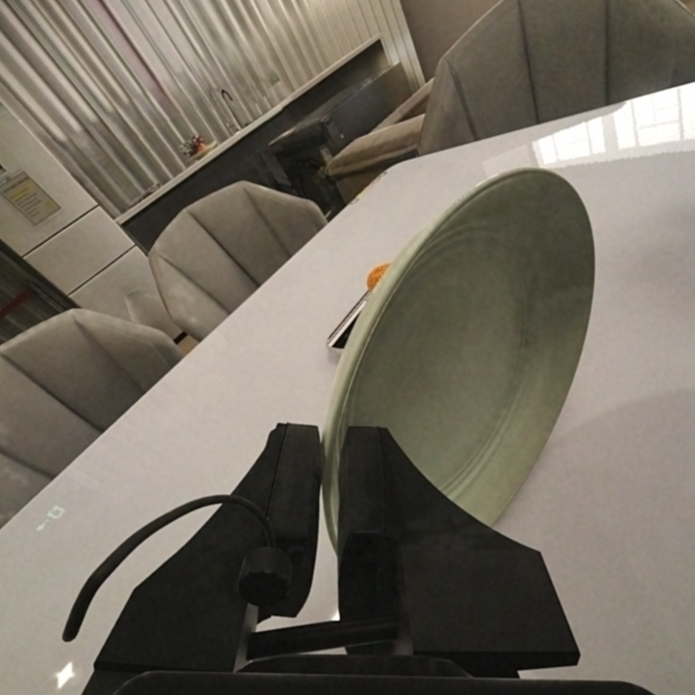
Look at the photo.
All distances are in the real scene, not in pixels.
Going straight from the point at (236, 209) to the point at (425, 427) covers 96.1 centimeters.
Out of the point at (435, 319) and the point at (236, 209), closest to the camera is the point at (435, 319).
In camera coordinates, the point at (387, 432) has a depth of 11.5 centimeters.
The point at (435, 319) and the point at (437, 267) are 2.3 centimeters apart.
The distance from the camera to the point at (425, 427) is 18.0 centimeters.
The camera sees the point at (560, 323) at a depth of 21.7 centimeters.
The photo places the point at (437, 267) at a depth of 14.8 centimeters.
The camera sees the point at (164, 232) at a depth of 93.2 centimeters.
